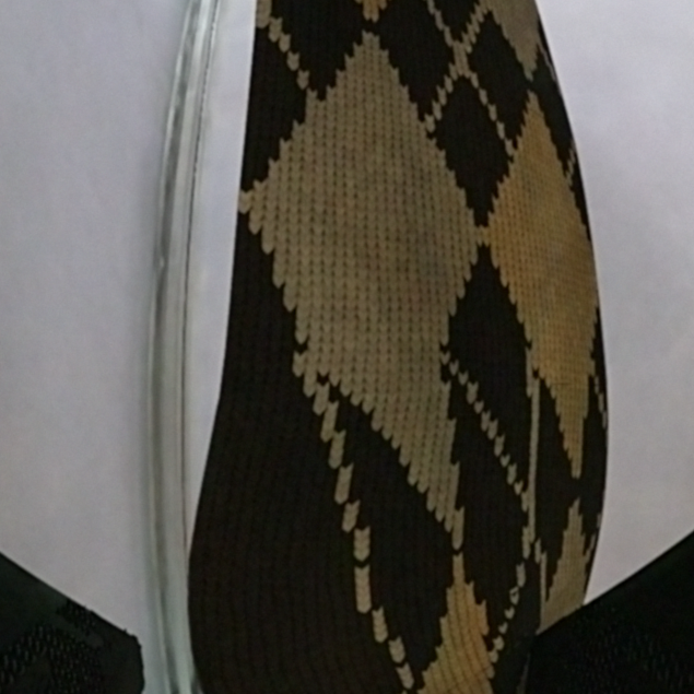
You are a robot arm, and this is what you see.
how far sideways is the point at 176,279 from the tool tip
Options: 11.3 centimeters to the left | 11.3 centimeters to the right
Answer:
11.3 centimeters to the left
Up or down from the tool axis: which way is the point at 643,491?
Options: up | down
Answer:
down
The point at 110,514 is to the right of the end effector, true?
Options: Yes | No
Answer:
No
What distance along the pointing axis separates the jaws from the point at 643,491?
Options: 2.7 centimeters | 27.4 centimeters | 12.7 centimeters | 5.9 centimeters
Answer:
27.4 centimeters
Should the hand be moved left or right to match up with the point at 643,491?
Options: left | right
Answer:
right
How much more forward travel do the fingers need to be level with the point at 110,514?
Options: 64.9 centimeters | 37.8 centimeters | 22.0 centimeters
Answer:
22.0 centimeters
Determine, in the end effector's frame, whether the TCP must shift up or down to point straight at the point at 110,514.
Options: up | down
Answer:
down
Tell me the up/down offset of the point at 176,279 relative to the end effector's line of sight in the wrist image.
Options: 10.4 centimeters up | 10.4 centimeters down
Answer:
10.4 centimeters up
